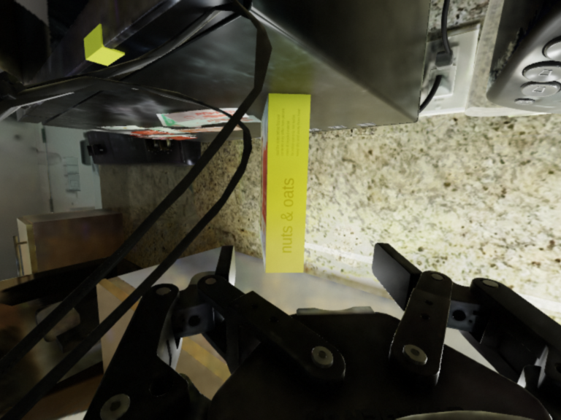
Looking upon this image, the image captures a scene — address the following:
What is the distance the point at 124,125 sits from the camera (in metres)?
0.379

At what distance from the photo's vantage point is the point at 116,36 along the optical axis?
120 millimetres

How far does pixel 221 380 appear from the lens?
0.269 m

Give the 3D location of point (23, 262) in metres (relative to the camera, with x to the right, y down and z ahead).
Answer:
(-1.100, 0.222, 0.994)

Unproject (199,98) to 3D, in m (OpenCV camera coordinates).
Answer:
(-0.077, -0.104, 0.230)

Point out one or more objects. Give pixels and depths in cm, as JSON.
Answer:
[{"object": "packet", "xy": [195, 113], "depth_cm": 27.9}]

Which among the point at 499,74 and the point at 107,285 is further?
the point at 107,285

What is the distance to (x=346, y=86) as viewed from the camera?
20.1 cm

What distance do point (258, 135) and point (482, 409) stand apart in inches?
19.06

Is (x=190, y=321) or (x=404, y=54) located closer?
(x=190, y=321)

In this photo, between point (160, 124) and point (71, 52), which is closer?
point (71, 52)

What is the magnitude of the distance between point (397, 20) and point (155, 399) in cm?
31.7

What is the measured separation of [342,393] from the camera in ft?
0.219

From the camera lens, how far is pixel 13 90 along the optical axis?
0.077 meters

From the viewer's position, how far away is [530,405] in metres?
0.068

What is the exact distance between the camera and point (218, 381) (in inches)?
10.74

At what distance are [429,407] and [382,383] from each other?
11 mm

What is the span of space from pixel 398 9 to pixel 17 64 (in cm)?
41.4
